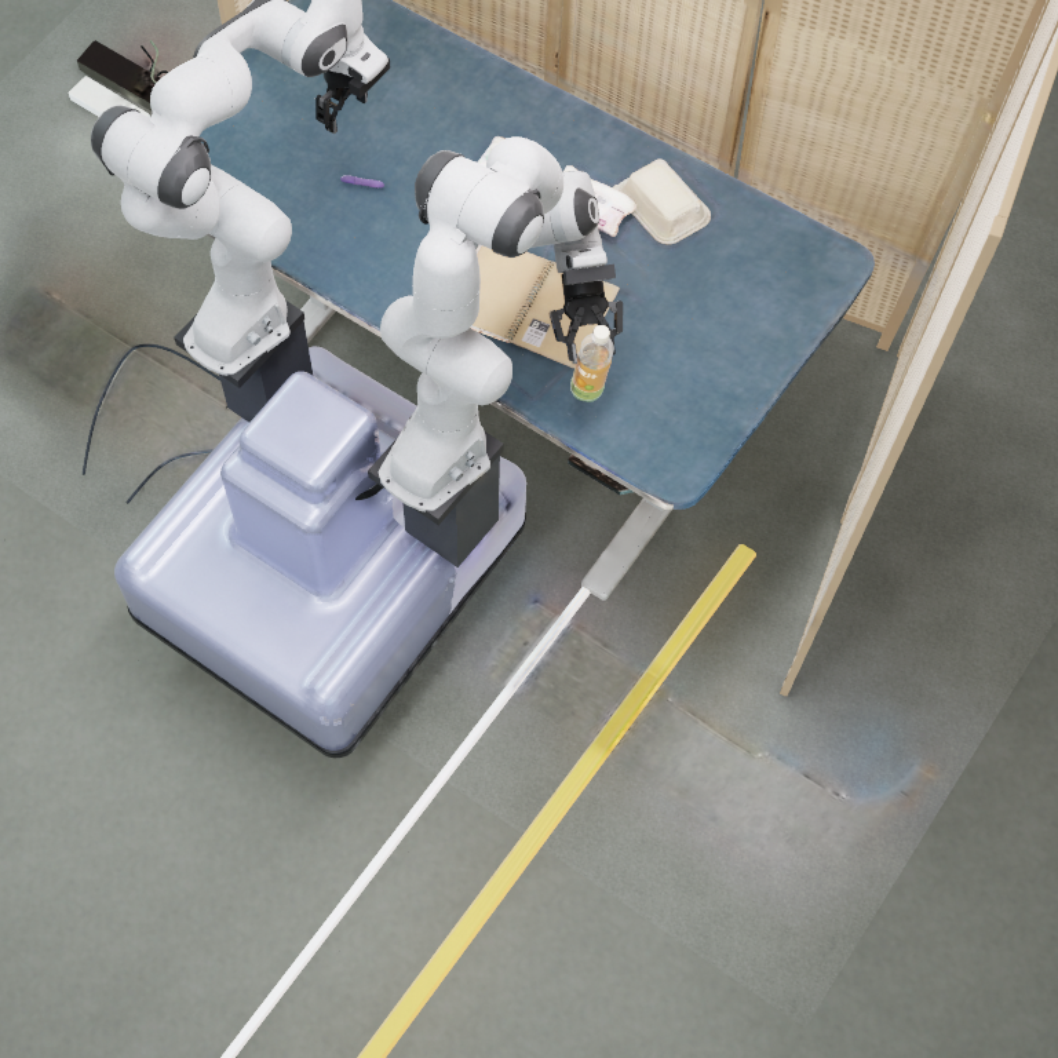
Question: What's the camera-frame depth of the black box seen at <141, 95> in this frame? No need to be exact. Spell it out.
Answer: Fifteen feet

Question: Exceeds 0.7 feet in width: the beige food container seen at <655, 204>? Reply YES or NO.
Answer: NO

